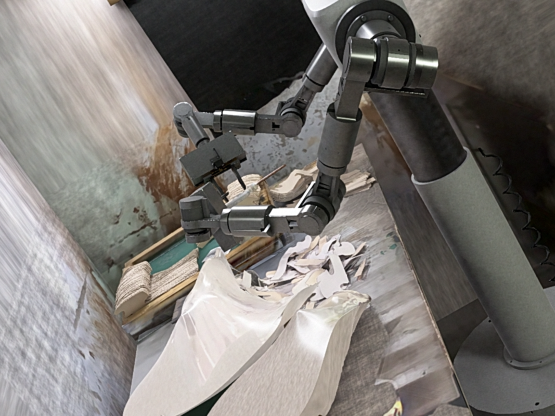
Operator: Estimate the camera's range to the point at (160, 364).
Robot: around 230 cm
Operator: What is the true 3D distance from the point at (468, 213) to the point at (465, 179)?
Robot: around 9 cm
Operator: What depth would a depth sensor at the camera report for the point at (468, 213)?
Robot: around 249 cm
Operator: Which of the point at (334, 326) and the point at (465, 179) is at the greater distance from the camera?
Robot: the point at (465, 179)
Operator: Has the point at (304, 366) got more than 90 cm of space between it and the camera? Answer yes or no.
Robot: yes
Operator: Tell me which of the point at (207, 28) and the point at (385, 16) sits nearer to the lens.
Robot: the point at (385, 16)
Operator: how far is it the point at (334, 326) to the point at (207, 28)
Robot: around 136 cm
